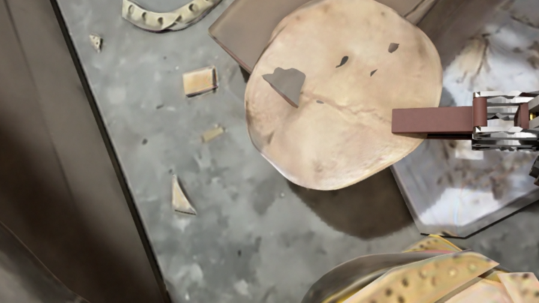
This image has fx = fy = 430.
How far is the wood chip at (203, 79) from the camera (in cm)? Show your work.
Physical size ≈ 4.2 cm
Endpoints: (183, 85), (216, 76)
Size in the image = sqrt((216 - 183)^2 + (85 - 76)^2) = 34 px
Depth = focal length * physical size / size in the image = 430 * 4.2 / 34 = 53.1 cm
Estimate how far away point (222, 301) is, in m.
0.465
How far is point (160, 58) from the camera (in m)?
0.550
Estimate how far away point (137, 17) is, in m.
0.565
